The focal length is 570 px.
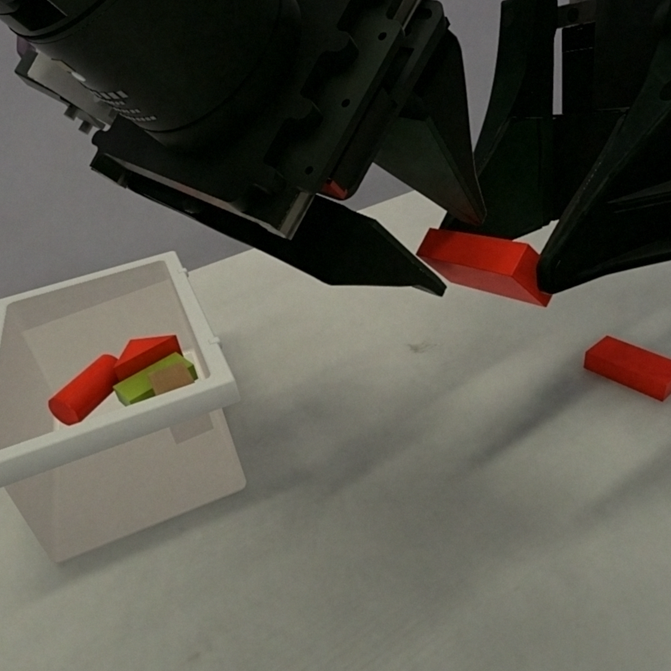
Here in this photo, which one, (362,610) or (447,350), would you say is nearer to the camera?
(362,610)

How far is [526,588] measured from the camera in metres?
0.249

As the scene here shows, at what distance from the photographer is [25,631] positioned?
0.265m

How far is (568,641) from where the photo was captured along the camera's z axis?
22.8cm

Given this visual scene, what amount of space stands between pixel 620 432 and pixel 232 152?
0.266m

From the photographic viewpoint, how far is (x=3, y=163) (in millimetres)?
526

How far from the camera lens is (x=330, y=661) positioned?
0.770 ft

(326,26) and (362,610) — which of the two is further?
(362,610)

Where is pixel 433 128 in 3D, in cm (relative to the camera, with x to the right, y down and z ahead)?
(3.0, -6.4, 17.9)

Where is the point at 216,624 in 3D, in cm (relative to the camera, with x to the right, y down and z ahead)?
(-5.3, 12.9, 25.5)

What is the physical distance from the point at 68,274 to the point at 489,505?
0.490 metres

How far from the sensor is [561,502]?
28.3cm

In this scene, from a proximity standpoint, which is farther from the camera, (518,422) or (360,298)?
(360,298)

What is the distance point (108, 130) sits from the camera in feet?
0.626

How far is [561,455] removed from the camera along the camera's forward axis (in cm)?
30.9

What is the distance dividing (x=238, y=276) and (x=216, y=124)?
0.400 metres

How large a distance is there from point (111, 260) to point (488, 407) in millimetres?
440
